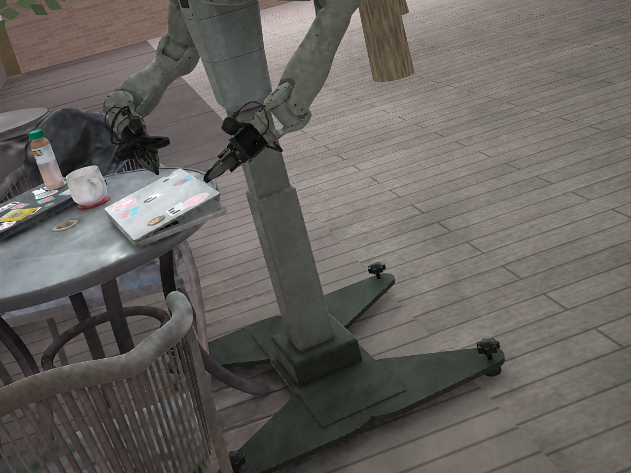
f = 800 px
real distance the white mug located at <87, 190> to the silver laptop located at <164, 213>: 40 centimeters
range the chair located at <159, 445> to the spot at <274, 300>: 173 centimeters
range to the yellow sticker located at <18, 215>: 213 centimeters
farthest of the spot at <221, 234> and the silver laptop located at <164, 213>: the spot at <221, 234>
